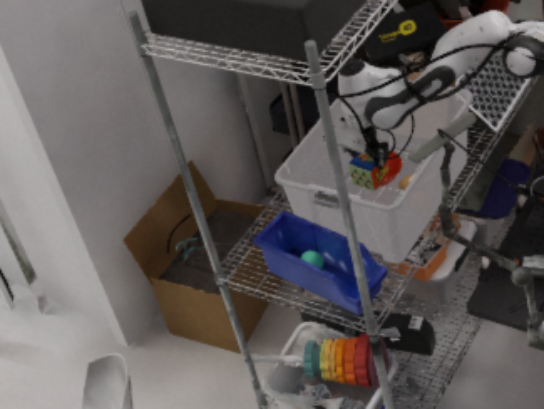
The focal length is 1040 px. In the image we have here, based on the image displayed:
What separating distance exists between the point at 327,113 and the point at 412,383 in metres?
1.302

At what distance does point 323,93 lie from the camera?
227.9 centimetres

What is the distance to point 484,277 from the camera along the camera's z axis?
2.776 meters

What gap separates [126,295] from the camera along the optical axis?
12.442 ft

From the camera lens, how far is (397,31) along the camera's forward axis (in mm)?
3323

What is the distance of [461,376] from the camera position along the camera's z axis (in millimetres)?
3493

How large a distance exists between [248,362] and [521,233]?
0.960 metres

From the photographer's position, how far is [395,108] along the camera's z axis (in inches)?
101.55

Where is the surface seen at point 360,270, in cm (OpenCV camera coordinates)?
(22.4, 16.5, 264.1)

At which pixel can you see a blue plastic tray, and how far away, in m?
[278,243], 2.996 m

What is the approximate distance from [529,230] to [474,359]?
0.815 meters

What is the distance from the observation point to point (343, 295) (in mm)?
2770

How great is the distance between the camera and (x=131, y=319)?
151.70 inches

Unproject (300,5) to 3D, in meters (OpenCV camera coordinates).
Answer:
(0.061, -0.424, 2.190)

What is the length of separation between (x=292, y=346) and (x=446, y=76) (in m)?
1.212
